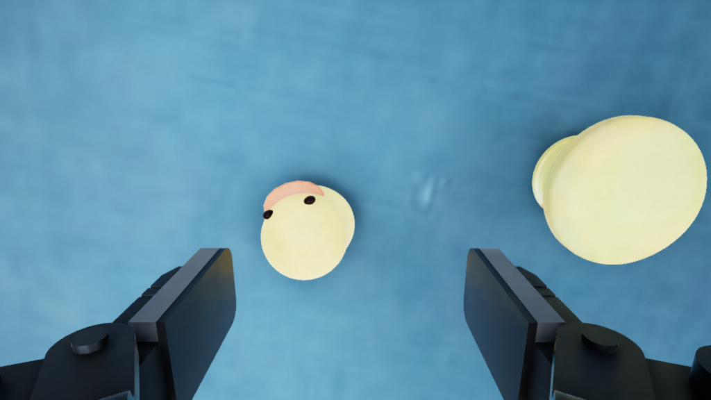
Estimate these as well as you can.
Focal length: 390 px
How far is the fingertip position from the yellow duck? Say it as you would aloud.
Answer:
three centimetres
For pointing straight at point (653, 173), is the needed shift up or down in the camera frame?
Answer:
up
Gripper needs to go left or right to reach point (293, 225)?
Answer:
left
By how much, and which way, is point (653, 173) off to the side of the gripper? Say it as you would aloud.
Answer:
nine centimetres to the right
